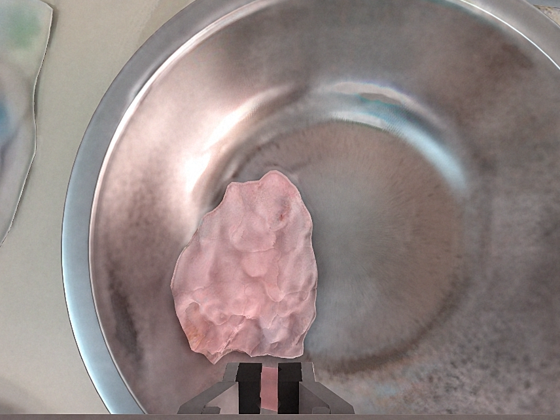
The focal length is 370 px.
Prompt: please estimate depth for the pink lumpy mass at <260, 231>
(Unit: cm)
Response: Approximately 23.8 centimetres.

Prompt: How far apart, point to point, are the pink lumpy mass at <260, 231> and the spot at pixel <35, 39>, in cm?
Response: Approximately 21.1 centimetres.

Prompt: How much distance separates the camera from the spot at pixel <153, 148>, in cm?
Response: Approximately 21.1 centimetres.

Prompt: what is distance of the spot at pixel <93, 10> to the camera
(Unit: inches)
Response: Approximately 10.5 inches.

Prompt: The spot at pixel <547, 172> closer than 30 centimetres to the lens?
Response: Yes.

